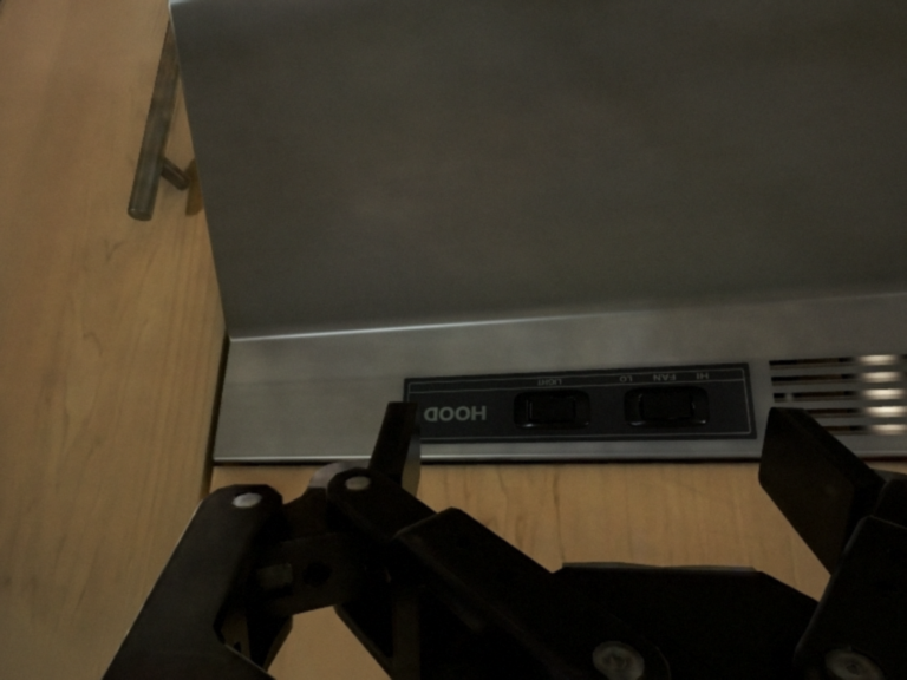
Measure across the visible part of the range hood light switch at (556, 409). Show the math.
Real size ≈ 1.7 cm
Endpoints: (530, 409), (572, 409)
Size in the image = 572 - 530 = 42 px
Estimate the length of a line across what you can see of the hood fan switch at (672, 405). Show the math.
Real size ≈ 1.7 cm
Endpoints: (643, 406), (689, 405)
Size in the image = √((689 - 643)² + (406 - 405)²) = 46 px
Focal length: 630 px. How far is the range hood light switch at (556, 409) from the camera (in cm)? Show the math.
Depth = focal length × real size / size in the image = 630 × 1.7 / 42 = 25.5 cm
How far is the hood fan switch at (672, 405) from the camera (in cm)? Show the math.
Depth = focal length × real size / size in the image = 630 × 1.7 / 46 = 23.3 cm
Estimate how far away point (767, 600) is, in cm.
8.8
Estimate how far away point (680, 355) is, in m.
0.256
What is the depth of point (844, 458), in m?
0.127
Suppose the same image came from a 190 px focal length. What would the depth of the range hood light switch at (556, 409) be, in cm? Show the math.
Depth = focal length × real size / size in the image = 190 × 1.7 / 42 = 7.7 cm
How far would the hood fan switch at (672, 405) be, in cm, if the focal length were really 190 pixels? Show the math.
Depth = focal length × real size / size in the image = 190 × 1.7 / 46 = 7.0 cm
